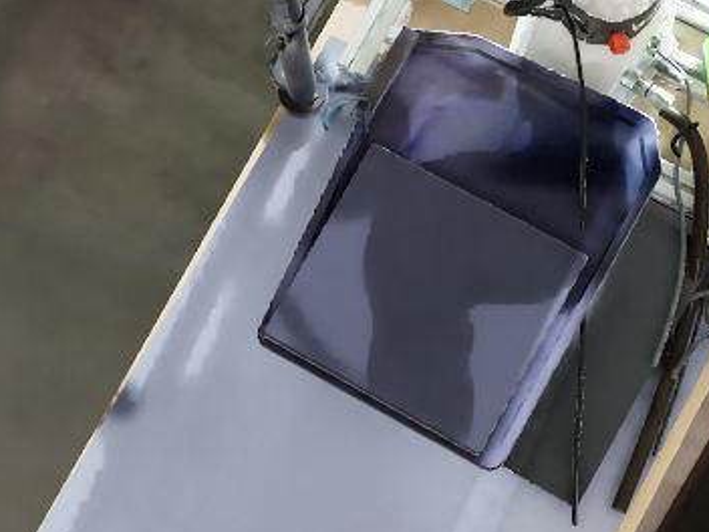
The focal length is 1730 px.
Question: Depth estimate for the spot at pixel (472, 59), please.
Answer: Approximately 1.90 meters.

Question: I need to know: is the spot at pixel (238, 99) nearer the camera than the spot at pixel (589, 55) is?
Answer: No.

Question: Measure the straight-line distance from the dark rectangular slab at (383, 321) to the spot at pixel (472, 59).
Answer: Approximately 0.31 meters.

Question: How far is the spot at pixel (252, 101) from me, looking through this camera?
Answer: Approximately 2.90 meters.

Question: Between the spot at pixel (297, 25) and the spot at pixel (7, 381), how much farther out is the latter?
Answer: Approximately 1.02 meters.

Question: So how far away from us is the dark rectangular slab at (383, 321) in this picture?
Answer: Approximately 1.83 meters.

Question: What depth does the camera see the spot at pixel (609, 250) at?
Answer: Approximately 1.84 meters.

